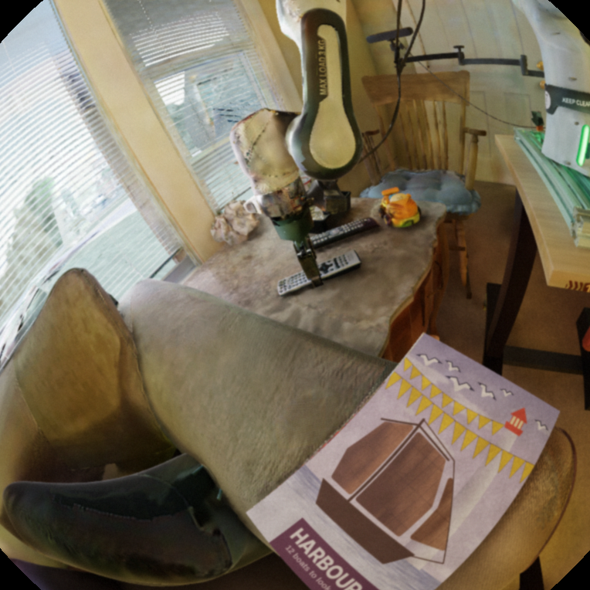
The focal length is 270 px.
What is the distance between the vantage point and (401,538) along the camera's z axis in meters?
0.12

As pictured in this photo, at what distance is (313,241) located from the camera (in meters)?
0.66

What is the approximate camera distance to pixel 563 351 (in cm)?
66.2

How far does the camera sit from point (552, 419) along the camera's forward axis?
12.5cm

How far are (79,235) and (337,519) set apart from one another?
0.90m

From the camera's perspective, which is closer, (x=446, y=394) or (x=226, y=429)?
(x=446, y=394)

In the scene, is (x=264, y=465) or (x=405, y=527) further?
(x=264, y=465)

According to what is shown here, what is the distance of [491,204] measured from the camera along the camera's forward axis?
142.8 cm

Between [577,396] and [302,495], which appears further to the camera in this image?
[577,396]

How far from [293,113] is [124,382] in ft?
1.70

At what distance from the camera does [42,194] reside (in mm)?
482

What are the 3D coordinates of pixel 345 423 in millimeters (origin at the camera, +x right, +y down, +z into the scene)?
(43, 110, 208)

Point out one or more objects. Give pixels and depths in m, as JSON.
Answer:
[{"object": "crumpled white cloth", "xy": [241, 227], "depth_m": 0.815}, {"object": "silver remote", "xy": [348, 259], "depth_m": 0.561}, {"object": "harbour day booklet", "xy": [395, 496], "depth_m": 0.148}, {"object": "dark green pillow", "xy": [162, 544], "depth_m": 0.146}, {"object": "window blind", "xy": [185, 12], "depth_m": 0.529}, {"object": "rocking chair", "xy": [452, 79], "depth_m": 0.767}]

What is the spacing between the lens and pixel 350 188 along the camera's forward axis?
5.208 ft

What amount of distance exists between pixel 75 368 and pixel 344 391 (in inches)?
16.50

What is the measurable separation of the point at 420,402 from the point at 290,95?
1.32 metres

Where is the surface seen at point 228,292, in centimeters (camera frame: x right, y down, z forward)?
(-17.1, -0.7, 67.1)

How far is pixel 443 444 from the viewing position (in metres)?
0.16
